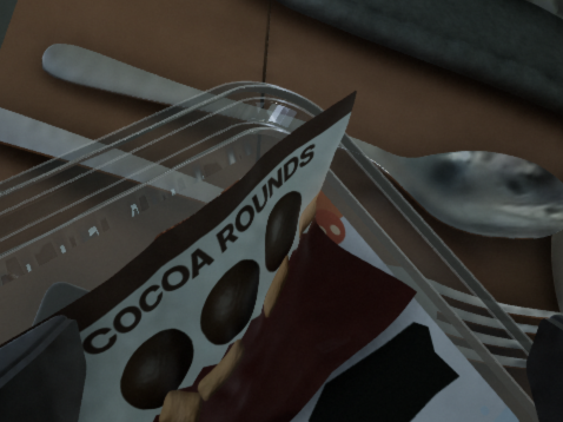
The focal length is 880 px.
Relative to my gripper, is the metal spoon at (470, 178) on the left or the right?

My answer: right.

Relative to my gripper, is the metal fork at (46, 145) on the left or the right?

My answer: left.

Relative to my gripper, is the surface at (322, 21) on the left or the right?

My answer: right.

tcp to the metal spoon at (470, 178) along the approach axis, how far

13.4 cm ahead.

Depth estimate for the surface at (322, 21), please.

Its depth is about 31.6 cm.

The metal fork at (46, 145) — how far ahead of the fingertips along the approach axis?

Looks like 10.1 cm.

